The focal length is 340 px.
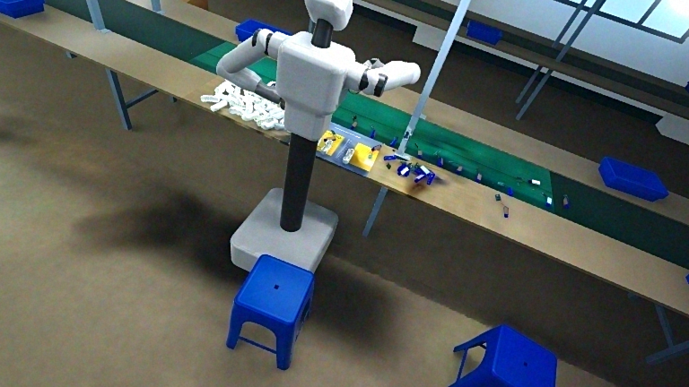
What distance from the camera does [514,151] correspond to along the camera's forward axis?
83.96 inches

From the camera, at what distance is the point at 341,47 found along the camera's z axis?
125.1cm

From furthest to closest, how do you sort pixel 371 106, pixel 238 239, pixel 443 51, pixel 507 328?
pixel 371 106
pixel 238 239
pixel 507 328
pixel 443 51

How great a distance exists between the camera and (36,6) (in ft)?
6.65

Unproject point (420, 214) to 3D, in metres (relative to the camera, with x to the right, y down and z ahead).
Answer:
(0.596, 0.166, 2.637)

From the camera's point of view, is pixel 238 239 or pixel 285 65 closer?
pixel 285 65

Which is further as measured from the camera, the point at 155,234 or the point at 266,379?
the point at 155,234

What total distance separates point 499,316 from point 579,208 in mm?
827

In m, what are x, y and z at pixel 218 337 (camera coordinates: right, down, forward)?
(-0.646, 0.738, 1.717)

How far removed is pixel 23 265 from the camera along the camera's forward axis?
175.3 centimetres

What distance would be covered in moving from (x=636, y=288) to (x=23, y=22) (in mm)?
3530

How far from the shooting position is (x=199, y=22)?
2422mm

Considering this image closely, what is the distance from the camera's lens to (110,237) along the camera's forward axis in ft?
6.43

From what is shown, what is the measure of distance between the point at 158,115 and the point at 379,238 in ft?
6.80

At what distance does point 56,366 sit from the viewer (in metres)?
1.49

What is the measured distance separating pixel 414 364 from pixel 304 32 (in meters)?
1.73

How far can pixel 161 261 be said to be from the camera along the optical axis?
1.93 m

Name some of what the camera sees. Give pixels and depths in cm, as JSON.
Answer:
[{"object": "grey metal post", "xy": [403, 145], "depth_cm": 179.6}, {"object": "stool", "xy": [518, 370], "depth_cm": 146.6}]
